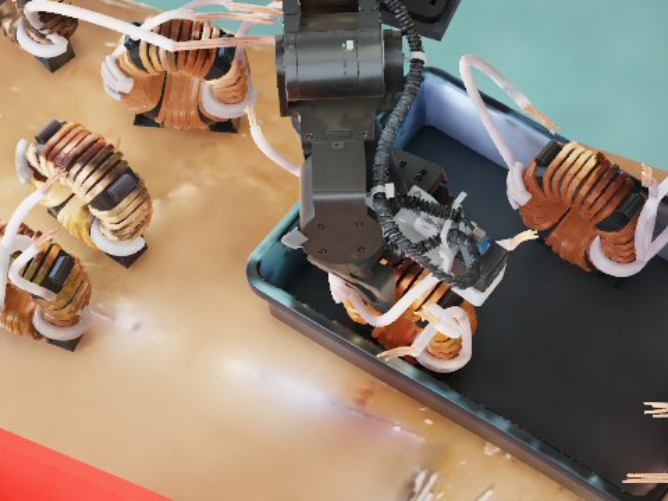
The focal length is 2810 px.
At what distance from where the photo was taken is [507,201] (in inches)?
88.45

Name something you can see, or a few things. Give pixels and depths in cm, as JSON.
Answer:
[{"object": "toroid", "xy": [592, 191], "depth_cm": 211.2}]

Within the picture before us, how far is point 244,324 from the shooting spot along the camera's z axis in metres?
2.202

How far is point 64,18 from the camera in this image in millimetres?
2284

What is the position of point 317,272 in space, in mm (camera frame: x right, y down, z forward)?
(-13, 17, 2220)

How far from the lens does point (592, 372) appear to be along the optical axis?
2.161 meters

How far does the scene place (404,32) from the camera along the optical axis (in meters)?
1.899

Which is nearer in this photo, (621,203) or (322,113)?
(322,113)

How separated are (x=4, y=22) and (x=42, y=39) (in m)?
0.059

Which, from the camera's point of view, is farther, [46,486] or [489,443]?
[489,443]

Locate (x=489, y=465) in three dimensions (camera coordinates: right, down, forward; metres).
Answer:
(0.117, 0.162, 2.127)

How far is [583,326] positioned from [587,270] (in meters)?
0.044

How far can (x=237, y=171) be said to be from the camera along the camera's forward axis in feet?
7.478

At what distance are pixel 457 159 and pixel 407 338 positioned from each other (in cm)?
20.2

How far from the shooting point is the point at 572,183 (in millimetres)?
2114

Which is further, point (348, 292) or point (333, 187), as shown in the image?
point (348, 292)

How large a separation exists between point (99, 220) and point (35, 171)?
66 mm

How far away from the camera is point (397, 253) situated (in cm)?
198.0
